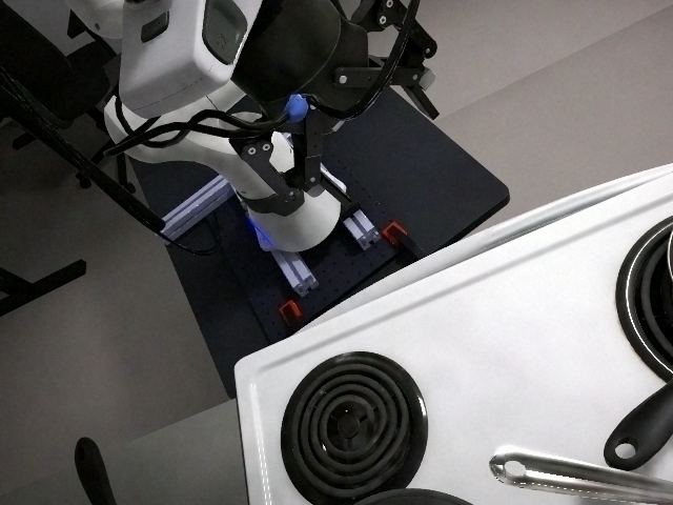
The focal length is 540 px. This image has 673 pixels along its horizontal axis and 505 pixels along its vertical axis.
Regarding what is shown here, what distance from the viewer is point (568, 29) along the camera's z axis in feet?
6.648

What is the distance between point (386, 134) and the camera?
1.087 metres

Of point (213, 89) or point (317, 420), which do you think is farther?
point (317, 420)

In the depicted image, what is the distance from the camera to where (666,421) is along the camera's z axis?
17.78 inches

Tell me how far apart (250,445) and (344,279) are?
0.347 m

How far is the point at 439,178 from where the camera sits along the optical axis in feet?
3.216

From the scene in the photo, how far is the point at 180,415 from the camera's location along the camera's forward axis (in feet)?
6.180

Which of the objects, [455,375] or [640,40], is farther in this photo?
[640,40]

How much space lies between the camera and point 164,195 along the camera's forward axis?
1.277 metres

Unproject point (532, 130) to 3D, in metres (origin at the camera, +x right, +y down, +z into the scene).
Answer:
(0.682, -0.422, 1.866)

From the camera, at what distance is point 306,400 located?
676mm

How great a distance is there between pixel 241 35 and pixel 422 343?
0.484 metres

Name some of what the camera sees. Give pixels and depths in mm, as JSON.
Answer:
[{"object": "small black frying pan", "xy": [655, 412], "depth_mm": 457}]

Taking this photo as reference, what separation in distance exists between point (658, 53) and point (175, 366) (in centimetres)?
202.5

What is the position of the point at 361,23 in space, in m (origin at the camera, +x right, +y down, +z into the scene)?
(0.015, -0.143, 0.336)

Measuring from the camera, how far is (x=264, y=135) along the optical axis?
352mm

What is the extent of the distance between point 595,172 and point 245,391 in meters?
1.420
